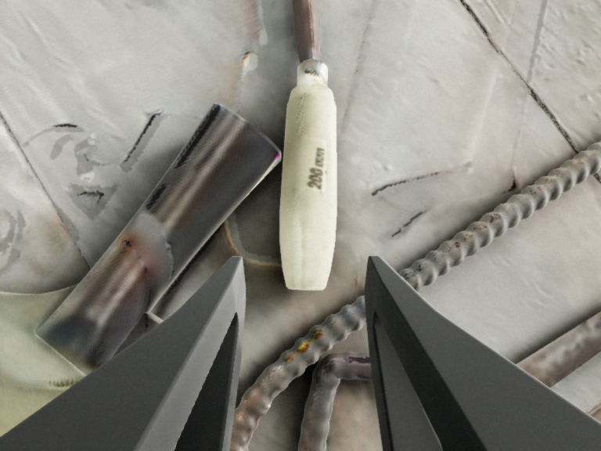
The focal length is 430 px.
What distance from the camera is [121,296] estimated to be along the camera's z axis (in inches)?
6.08

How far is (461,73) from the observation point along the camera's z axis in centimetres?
19.4

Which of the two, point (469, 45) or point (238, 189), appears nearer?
point (238, 189)

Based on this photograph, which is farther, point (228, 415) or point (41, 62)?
point (41, 62)

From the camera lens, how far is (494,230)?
6.75 inches

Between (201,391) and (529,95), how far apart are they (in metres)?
0.18

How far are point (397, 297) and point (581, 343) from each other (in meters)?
0.13

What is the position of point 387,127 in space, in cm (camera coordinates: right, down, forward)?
(3.8, -4.3, 19.0)

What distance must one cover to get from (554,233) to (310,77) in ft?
0.40

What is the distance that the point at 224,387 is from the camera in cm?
9.8

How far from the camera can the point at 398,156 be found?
0.615 feet

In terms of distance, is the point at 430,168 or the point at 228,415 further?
the point at 430,168

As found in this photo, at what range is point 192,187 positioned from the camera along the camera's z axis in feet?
0.52

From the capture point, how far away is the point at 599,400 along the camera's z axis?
0.17 meters

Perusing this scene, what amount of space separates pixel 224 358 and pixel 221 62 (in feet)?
0.46

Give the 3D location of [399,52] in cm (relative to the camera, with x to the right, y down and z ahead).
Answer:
(4.5, -7.8, 19.5)

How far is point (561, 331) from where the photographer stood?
0.18m
